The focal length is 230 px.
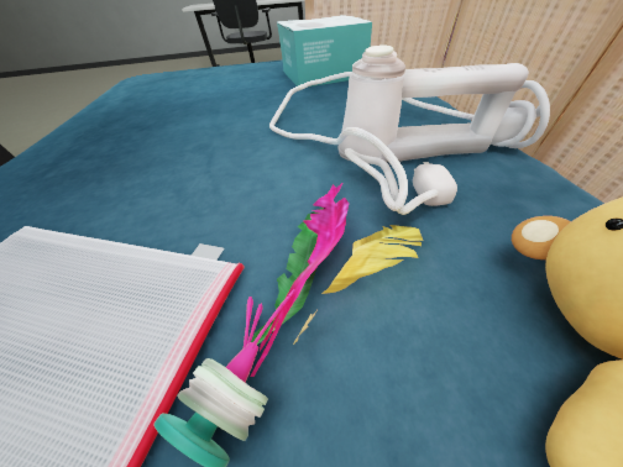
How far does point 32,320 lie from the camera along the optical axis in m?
0.175

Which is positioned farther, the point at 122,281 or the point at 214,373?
the point at 122,281

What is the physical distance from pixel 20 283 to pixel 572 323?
1.276 feet

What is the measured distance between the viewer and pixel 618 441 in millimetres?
82

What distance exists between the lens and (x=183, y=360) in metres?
0.145

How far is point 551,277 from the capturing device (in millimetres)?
129

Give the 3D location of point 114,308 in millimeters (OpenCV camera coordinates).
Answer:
(-139, 53, 175)

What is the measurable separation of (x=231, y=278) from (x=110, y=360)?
8.2cm

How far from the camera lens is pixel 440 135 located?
0.272 metres

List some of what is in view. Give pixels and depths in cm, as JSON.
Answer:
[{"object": "colourful feather shuttlecock", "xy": [205, 393], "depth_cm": 10.6}, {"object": "white handheld steamer", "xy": [370, 109], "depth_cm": 23.9}]

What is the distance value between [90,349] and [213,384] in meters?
0.107

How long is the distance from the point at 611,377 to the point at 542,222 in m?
0.092

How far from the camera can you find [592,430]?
0.087 metres

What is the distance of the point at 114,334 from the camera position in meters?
0.161

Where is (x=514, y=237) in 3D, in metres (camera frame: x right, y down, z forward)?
(0.146, 0.002, 0.155)

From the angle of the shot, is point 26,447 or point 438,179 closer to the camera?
point 26,447

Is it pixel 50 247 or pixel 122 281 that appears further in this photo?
pixel 50 247

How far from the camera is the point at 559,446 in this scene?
0.092 metres
